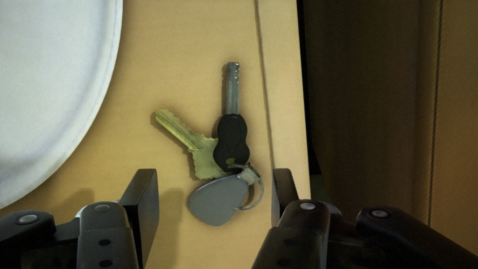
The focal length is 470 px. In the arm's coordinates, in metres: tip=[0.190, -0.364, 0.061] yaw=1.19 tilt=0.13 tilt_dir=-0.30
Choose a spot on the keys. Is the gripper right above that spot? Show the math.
Keys: at (212, 152)
Where the gripper would land: (219, 122)
Error right in the image ≈ -0.005 m
Error up in the image ≈ -0.018 m
Image right, in the arm's axes = (cos(yaw), sin(yaw)) = (cos(1.19), sin(1.19)) = (0.372, 0.928)
Image up, in the arm's axes = (-sin(yaw), cos(yaw)) = (-0.928, 0.372)
Move = error right × image right + error up × image up = -0.005 × (0.372, 0.928) + (-0.018) × (-0.928, 0.372) = (0.015, -0.011) m
New position = tip + move = (0.190, -0.364) + (0.015, -0.011) = (0.205, -0.375) m
Length of the move = √(0.015² + (-0.011)²) = 0.019 m
Lined up (within 0.02 m)? 0.019 < 0.02, so yes
